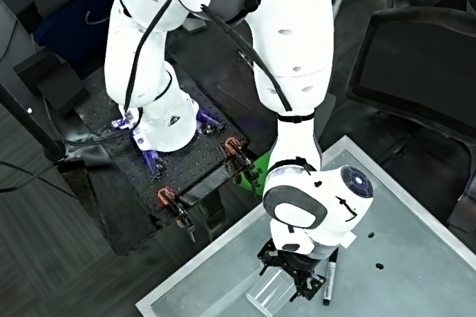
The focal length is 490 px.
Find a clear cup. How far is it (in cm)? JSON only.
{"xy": [270, 303], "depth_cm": 103.0}
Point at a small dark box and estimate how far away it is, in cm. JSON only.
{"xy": [56, 85], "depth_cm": 134.7}
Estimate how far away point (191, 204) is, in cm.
122.4
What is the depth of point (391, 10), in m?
1.325
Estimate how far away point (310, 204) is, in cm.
82.1
